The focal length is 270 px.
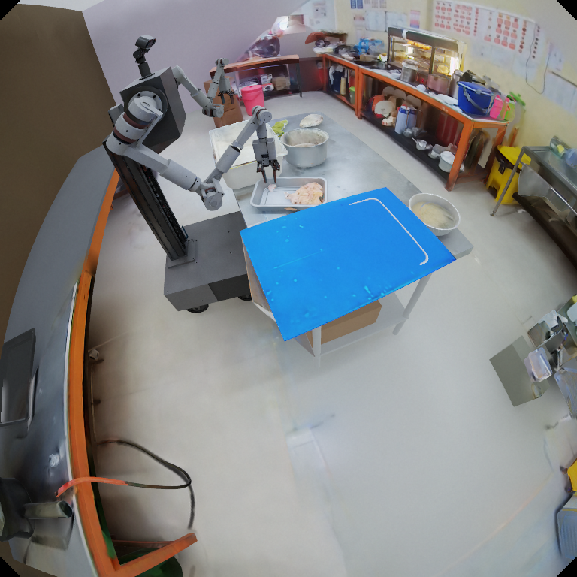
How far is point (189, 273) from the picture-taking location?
59.88 inches

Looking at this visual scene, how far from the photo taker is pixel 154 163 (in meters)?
0.73

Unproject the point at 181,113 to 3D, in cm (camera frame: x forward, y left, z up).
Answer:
(95.4, 47.0, 76.9)

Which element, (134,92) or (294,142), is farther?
(294,142)

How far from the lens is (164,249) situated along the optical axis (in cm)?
148.4

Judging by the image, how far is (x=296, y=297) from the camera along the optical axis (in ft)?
2.36

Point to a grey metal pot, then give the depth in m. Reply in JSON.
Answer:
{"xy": [312, 134], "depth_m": 1.273}

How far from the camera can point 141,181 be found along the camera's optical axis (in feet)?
3.50

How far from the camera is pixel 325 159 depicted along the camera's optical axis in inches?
50.30

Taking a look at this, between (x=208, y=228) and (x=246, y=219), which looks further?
(x=208, y=228)

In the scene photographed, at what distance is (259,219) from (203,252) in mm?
681

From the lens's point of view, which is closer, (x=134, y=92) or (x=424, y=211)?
(x=134, y=92)

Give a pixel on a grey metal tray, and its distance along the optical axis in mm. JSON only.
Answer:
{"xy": [270, 198], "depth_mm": 1123}

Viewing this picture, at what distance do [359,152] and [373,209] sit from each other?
2.008 ft

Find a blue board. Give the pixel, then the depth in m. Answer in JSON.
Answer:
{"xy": [294, 267], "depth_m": 0.779}

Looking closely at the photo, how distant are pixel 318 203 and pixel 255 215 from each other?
0.844ft

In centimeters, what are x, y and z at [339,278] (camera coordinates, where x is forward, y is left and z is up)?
(74.3, -14.3, 2.8)

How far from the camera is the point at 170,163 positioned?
2.511 ft

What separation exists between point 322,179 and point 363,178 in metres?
0.21

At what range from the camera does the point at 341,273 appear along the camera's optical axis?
2.465 ft
